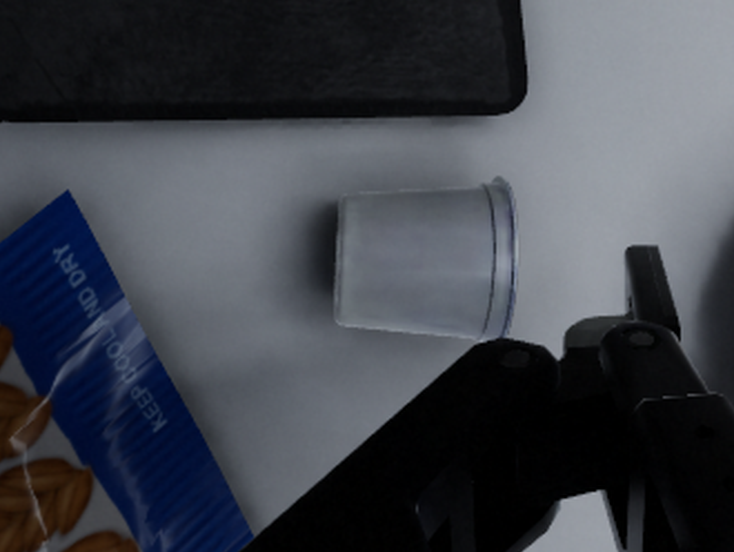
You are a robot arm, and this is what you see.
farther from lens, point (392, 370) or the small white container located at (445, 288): Point (392, 370).
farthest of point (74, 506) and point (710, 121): Point (710, 121).
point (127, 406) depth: 219 millimeters.
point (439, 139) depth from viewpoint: 256 millimeters.
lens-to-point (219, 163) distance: 243 millimeters.
